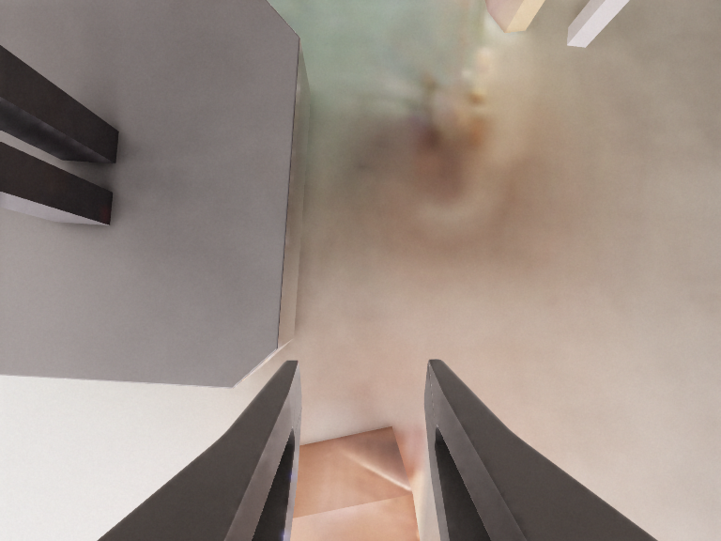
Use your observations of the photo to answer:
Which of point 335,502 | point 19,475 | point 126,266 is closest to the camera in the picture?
point 335,502

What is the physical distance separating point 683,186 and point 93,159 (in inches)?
43.80

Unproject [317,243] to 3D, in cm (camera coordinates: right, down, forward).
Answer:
(-8.7, -5.5, 96.7)

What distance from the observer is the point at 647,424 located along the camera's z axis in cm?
96.0

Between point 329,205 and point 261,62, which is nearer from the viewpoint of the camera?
point 261,62

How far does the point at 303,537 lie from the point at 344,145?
0.710 m

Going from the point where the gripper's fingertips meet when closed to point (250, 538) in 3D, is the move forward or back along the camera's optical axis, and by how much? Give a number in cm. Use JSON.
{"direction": "back", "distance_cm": 4.7}

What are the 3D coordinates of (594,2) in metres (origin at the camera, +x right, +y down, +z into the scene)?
(0.444, -0.508, 0.896)

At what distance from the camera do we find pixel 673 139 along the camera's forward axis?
0.998 metres

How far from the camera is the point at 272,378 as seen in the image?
0.096 metres

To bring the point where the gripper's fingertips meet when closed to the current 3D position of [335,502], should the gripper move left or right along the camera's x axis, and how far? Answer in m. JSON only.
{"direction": "left", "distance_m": 0.034}

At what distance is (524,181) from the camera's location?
0.985 metres

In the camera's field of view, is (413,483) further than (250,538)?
Yes

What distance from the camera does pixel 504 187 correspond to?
0.983 metres

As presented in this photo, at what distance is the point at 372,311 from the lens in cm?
96.1

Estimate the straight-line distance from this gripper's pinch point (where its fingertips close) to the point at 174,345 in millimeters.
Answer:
657

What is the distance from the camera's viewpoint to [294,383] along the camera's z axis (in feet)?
0.321

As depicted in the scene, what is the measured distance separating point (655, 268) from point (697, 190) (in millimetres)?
190

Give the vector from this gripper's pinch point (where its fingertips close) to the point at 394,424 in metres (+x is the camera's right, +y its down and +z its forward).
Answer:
(0.068, 0.282, 0.838)

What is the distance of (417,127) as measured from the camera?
98.7cm

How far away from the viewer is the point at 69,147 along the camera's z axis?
646 mm

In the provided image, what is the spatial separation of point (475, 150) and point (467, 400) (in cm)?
96.7

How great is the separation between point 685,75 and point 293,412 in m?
1.236

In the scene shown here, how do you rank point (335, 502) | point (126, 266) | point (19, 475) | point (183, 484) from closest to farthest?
point (183, 484)
point (335, 502)
point (126, 266)
point (19, 475)

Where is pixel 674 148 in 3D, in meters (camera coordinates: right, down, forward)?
(0.662, -0.256, 0.997)

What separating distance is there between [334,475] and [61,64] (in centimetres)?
76.0

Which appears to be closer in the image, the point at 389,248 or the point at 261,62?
the point at 261,62
